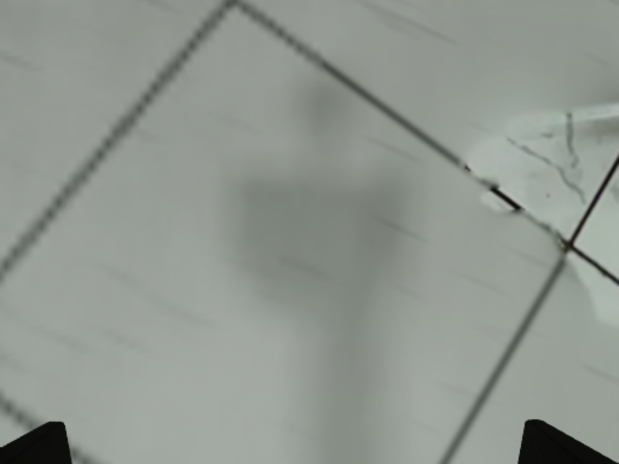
Could you estimate how far the spot at (521, 167) is from the camera? Use a full sentence.
The spot at (521, 167) has a depth from the camera of 53.6 centimeters.
please estimate depth for the spot at (248, 209)
Use a full sentence.
From the lens, the spot at (248, 209) is about 49.2 centimeters away.
Measure the spot at (573, 296) to the spot at (248, 209), straight line. Use a full sentence.
Measured point to point, the spot at (573, 296) and the spot at (248, 209) are 30.9 centimeters apart.
Depth reading at the spot at (573, 296)? Use a full sentence.
The distance from the camera to the spot at (573, 296) is 52.2 centimeters.
distance camera the spot at (210, 383)
Use a full sentence.
The distance between the lens and the spot at (210, 383) is 46.5 centimeters.
